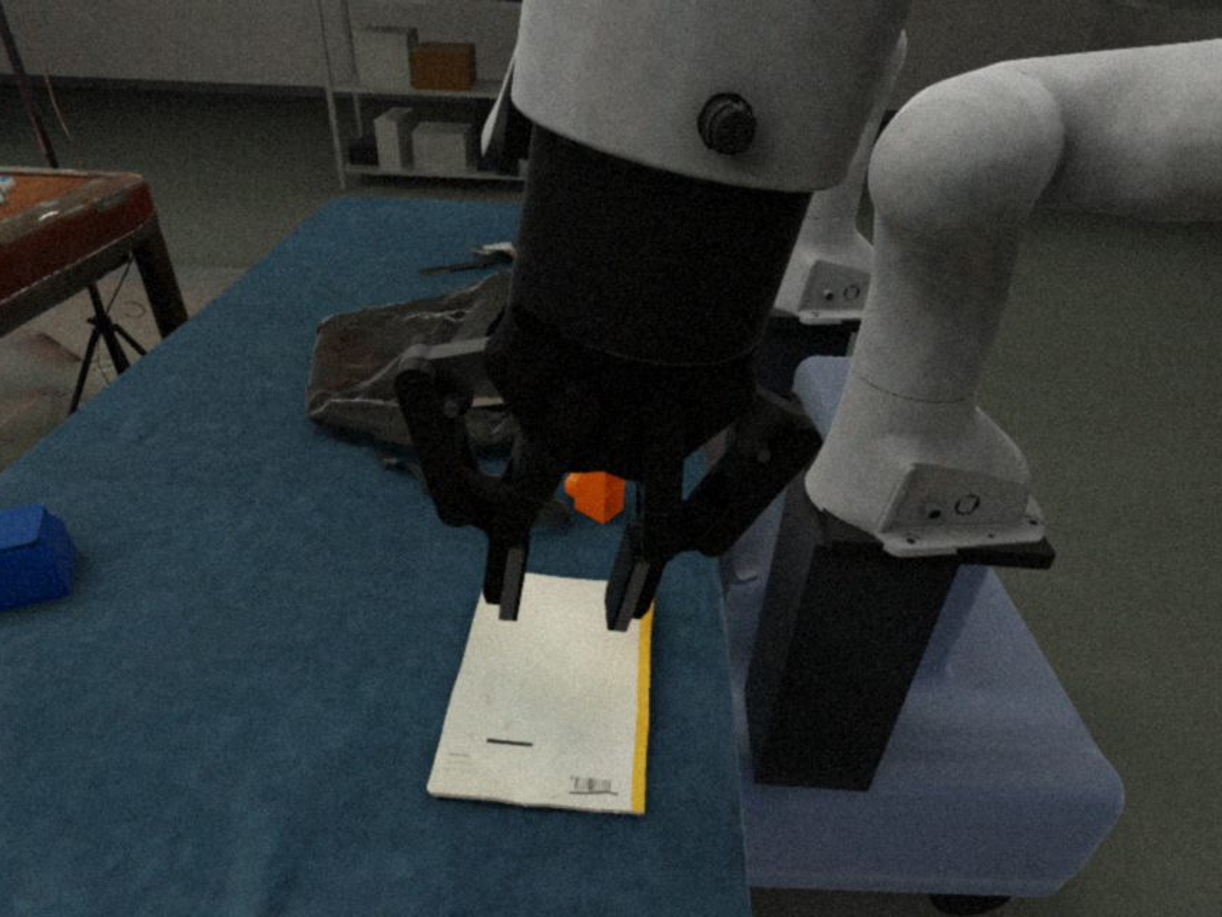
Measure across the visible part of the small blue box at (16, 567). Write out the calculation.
Physical size ≈ 8.1 cm
Opposite edges: (3, 510), (26, 605)
Apparent size = √((26 − 3)² + (605 − 510)²) = 98 px
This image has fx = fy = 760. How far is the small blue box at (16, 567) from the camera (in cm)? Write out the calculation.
Distance = focal length × physical size ÷ apparent size = 760 × 8.1 ÷ 98 = 62.8 cm
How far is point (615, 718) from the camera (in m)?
0.547
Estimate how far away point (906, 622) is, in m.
0.776
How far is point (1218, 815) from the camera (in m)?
1.356
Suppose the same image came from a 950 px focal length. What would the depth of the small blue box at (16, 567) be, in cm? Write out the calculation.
Distance = focal length × physical size ÷ apparent size = 950 × 8.1 ÷ 98 = 78.5 cm
